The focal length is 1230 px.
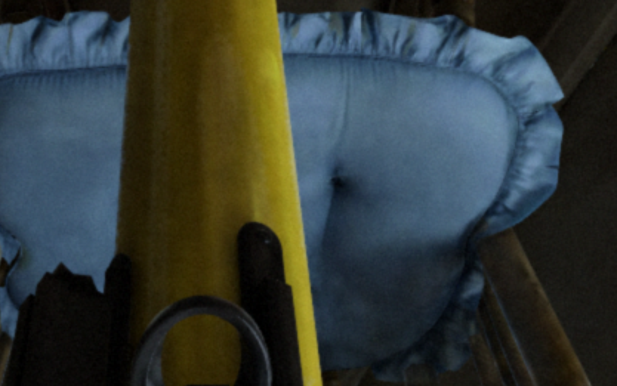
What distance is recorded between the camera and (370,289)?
3.409 feet

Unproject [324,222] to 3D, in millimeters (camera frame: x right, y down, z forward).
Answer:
(12, 24, 1007)

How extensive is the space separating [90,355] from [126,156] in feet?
0.357

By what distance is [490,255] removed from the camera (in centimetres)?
98.4

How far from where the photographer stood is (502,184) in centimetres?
99.9

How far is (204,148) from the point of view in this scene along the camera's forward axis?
403mm

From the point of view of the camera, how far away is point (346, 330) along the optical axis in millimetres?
1081

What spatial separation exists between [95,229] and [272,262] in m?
0.633

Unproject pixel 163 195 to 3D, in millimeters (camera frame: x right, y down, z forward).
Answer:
(-46, 1, 388)

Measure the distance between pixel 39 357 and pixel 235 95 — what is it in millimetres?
141

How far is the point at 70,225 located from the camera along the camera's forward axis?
96.8 centimetres

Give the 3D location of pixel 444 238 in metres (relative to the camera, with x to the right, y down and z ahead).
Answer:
(0.106, 0.036, 1.001)

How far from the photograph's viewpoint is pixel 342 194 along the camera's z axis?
998 millimetres

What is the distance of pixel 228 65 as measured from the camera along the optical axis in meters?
0.443

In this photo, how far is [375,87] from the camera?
3.028 ft
